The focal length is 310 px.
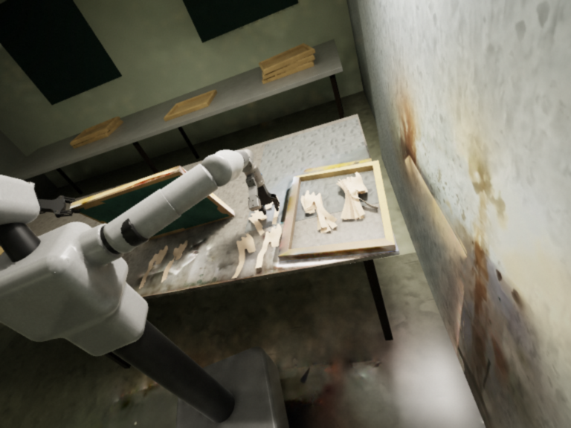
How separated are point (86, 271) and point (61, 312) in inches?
4.88

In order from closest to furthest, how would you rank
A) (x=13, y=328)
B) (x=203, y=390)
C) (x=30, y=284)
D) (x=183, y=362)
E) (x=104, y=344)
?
(x=30, y=284)
(x=13, y=328)
(x=104, y=344)
(x=183, y=362)
(x=203, y=390)

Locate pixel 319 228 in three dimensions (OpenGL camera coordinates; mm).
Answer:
(130, -56, -1173)

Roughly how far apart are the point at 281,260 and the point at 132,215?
0.538 metres

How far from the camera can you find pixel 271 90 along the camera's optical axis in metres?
2.757

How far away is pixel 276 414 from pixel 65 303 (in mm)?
997

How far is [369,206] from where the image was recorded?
3.837 ft

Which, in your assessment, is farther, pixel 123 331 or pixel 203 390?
pixel 203 390

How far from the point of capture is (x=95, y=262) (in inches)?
30.33

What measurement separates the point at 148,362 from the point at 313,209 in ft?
2.637

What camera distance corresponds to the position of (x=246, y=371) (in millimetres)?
1479

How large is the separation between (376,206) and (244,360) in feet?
3.309

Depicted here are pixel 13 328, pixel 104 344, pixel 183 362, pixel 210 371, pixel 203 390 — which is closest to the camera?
pixel 13 328

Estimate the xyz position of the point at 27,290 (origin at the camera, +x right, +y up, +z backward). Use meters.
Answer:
(-0.590, -0.175, -0.702)

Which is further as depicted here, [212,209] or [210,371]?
[210,371]

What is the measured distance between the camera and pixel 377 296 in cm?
137.9

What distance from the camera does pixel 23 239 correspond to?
741 millimetres

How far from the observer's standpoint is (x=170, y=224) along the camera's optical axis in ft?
4.696

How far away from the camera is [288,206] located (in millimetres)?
1311

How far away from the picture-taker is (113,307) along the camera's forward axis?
809 mm

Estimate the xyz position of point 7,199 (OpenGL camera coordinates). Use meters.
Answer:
(-0.633, 0.033, -0.696)

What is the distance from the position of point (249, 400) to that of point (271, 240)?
2.465 ft

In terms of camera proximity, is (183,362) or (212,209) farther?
(212,209)
